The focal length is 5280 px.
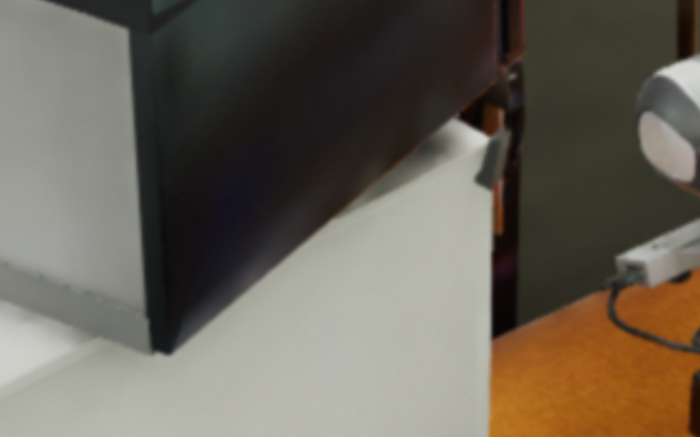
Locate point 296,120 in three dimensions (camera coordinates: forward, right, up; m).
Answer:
(3.269, -0.033, 0.061)

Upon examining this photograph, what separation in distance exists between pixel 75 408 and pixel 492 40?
388 mm

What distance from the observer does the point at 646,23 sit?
5.67 meters

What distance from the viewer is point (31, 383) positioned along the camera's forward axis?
128.02 inches

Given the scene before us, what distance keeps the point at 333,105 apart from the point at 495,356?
1.12 m

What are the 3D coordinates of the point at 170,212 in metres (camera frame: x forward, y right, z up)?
(3.175, -0.108, 0.004)

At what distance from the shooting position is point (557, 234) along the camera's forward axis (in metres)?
5.32

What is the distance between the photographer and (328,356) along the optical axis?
3.44 metres

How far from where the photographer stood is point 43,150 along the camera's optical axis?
3.20 metres

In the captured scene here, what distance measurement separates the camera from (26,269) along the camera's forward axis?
3.26 metres

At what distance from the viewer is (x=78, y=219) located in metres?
3.21

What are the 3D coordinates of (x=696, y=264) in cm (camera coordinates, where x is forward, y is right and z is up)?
(407.9, 26.7, -3.5)

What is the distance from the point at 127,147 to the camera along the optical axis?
315.6 centimetres

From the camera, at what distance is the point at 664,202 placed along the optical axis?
5374 mm

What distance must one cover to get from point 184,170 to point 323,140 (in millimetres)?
156

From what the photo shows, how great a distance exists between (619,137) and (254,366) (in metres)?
2.12
